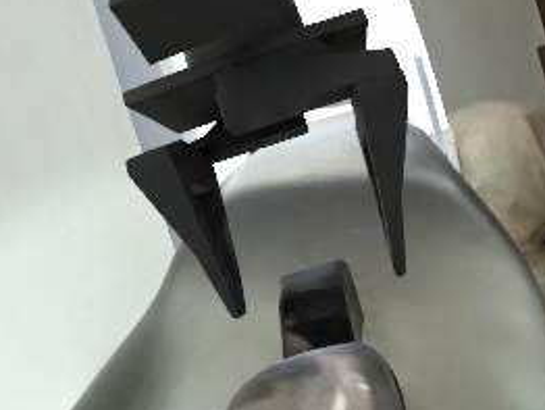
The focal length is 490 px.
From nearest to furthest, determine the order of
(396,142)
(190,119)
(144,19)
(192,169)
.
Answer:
(144,19) → (396,142) → (192,169) → (190,119)

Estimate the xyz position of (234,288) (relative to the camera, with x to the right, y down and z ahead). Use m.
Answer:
(-0.016, 0.035, 0.205)

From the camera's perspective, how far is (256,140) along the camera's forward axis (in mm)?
225

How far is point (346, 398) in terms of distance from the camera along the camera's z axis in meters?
0.12

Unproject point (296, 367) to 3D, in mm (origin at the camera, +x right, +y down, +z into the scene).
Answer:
(8, 48, 140)

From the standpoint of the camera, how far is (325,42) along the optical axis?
18.5 cm

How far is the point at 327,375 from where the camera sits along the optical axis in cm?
13.0

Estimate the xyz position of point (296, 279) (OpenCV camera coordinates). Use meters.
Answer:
(0.011, 0.033, 0.214)

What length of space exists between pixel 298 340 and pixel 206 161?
100 millimetres

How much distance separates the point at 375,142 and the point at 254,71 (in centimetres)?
5.3

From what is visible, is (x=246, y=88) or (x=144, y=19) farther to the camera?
(x=246, y=88)

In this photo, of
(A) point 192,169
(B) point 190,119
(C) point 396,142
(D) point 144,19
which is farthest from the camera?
(B) point 190,119

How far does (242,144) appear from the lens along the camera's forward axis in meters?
0.23

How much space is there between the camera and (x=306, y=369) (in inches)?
5.39

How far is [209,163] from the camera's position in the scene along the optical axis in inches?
9.42

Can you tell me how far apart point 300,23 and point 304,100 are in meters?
0.04

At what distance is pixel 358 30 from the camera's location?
0.18 meters

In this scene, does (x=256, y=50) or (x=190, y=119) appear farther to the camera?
(x=190, y=119)

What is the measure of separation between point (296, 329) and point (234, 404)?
0.06 metres

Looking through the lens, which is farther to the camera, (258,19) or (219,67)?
(219,67)

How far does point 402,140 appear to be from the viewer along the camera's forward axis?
0.18m

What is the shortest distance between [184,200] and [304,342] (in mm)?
72

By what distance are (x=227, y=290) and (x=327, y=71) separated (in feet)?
0.31
